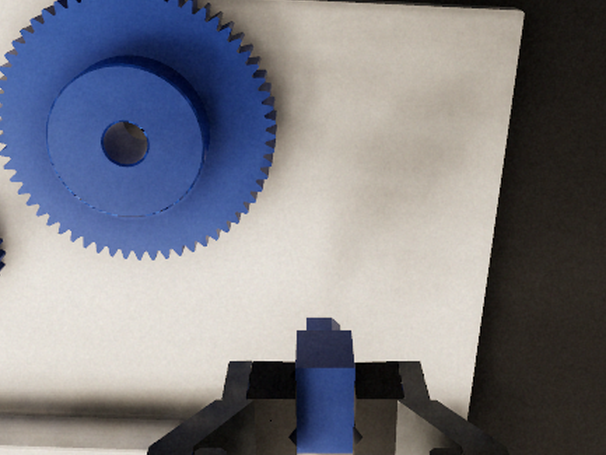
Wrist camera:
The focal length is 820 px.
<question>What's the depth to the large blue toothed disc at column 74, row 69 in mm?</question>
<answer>From the lens, the large blue toothed disc at column 74, row 69 is about 178mm away.</answer>
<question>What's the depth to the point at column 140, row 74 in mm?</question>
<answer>From the lens, the point at column 140, row 74 is about 168mm away.</answer>
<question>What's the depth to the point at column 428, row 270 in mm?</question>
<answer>From the lens, the point at column 428, row 270 is about 206mm away.</answer>
